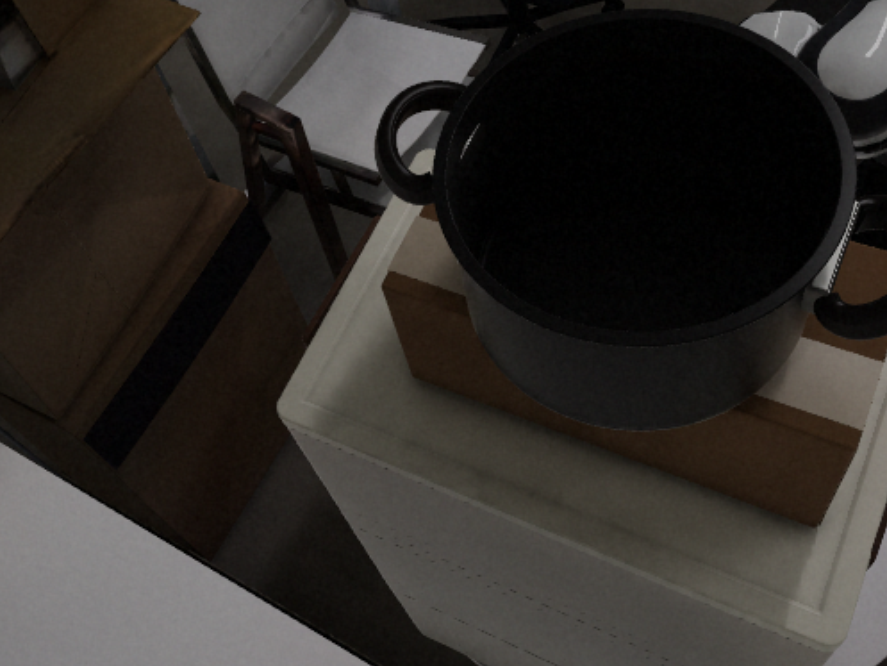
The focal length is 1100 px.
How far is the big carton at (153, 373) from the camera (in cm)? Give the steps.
Physical size ≈ 64.6 cm
Edge pixels: (66, 473), (269, 244)
Apparent size = √((269 - 66)² + (473 - 244)²) = 306 px
Depth = focal length × physical size / apparent size = 1100 × 64.6 / 306 = 232.2 cm
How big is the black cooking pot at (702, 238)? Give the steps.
Physical size ≈ 24.2 cm
Edge pixels: (465, 297), (845, 118)
Apparent size = √((845 - 465)² + (297 - 118)²) = 420 px
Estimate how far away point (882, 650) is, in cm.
149.3
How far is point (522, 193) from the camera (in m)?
0.81
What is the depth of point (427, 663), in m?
2.32
